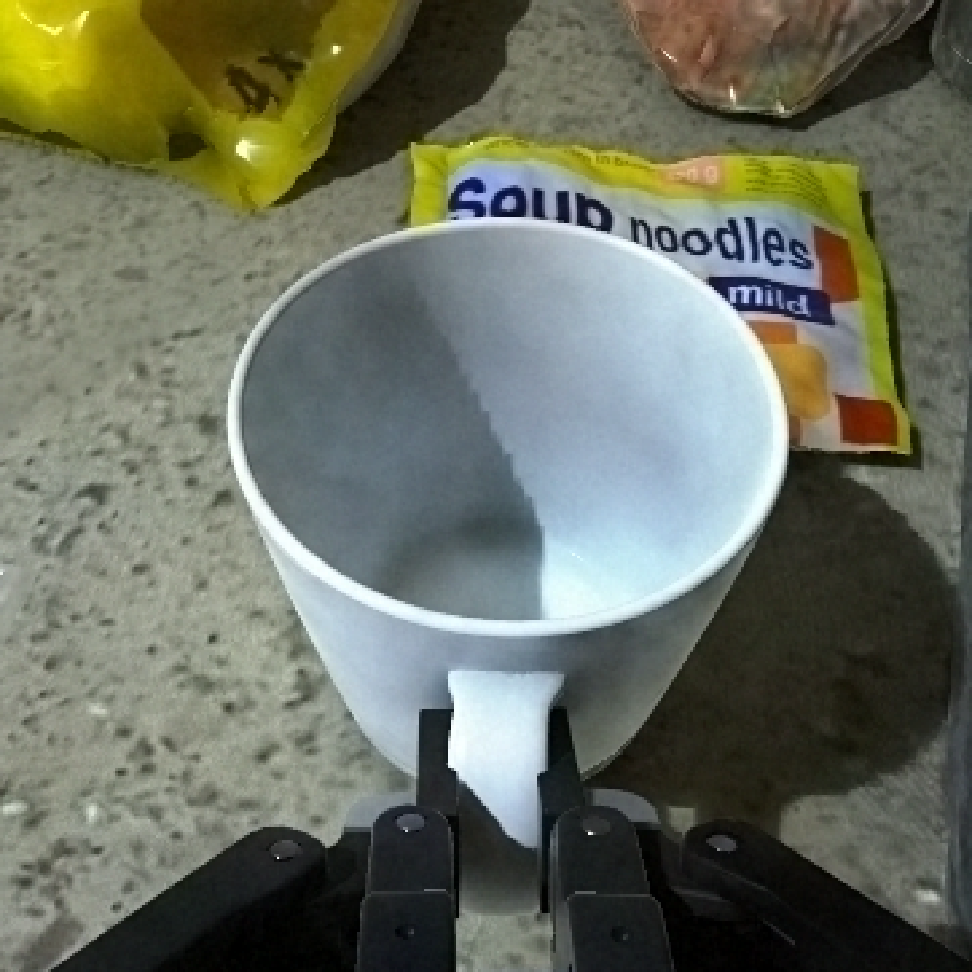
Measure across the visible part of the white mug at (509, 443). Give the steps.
Actual span ≈ 11.5 cm
Opposite edges: (392, 234), (655, 705)
Apparent span = sqrt((655 - 392)^2 + (705 - 234)^2) = 539 px
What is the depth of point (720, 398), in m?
0.228
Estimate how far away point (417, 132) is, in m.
0.409
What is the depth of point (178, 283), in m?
0.367
